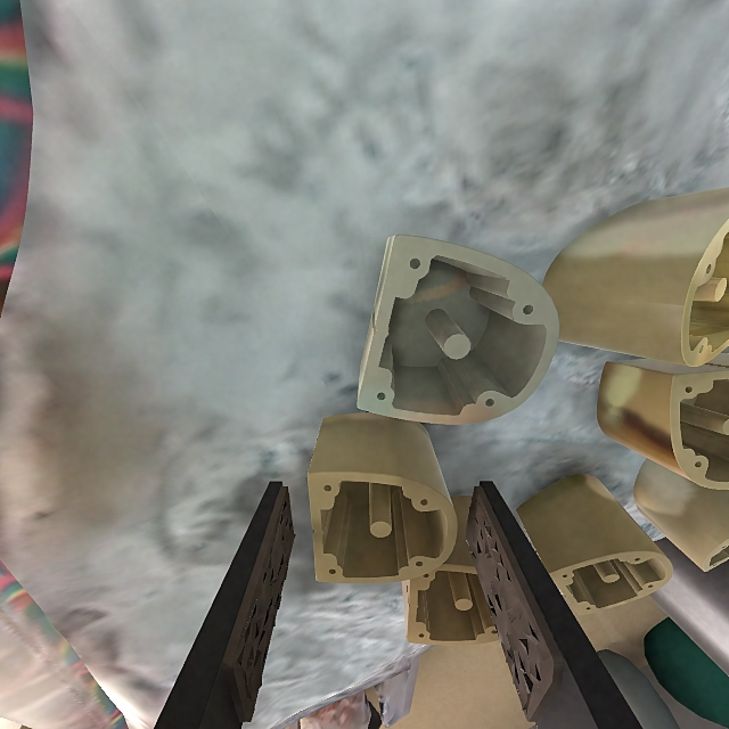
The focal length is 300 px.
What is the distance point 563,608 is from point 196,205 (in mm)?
128

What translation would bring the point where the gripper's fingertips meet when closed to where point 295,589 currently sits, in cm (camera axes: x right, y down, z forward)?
(-3.8, 5.5, 3.8)

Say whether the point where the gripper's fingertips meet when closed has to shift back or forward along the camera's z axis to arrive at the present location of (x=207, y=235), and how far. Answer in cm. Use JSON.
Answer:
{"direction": "back", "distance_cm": 2.1}

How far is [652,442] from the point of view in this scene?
0.397 ft

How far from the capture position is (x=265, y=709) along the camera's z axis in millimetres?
169

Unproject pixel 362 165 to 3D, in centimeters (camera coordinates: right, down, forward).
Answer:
(0.0, -5.5, 8.4)

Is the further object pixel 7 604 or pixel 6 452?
pixel 7 604

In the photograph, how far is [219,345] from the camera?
98 millimetres

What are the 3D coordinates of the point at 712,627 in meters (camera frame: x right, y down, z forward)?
(0.377, 0.285, 0.327)

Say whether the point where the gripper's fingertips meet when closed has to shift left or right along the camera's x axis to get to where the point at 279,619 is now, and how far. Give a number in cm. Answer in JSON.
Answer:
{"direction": "left", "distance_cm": 4.6}

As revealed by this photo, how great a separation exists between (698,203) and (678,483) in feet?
0.443

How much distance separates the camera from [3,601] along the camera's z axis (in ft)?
0.402

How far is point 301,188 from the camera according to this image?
82mm

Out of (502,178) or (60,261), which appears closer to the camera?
(60,261)

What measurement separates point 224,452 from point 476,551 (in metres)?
0.094

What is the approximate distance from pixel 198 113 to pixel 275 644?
209 mm

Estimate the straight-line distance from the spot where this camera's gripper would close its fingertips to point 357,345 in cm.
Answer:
5.8

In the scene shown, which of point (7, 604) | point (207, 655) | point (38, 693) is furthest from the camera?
point (38, 693)

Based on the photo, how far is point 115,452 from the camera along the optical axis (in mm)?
91

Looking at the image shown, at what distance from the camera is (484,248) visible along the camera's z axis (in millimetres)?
108

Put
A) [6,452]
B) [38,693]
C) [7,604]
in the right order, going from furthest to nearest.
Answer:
[38,693], [7,604], [6,452]

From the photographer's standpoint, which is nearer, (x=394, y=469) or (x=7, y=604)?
(x=394, y=469)

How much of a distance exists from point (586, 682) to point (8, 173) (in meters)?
0.168

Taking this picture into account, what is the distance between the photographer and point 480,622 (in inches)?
5.00

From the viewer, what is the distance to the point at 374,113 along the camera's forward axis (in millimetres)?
78

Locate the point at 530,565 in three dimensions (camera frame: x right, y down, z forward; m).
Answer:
(0.040, 0.049, 0.073)

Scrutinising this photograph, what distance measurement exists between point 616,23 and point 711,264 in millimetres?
64
